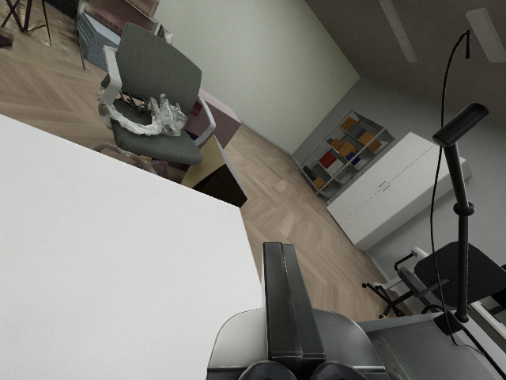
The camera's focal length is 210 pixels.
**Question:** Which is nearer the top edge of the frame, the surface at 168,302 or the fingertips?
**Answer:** the fingertips

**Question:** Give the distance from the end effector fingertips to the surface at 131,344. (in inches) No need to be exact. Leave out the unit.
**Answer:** 8

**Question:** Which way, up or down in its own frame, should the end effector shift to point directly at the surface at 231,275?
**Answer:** down

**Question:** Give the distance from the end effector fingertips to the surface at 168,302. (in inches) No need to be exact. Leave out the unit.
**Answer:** 9

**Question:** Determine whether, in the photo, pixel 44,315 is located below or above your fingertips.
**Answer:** below

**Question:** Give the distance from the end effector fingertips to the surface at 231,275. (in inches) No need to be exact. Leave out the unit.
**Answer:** 11

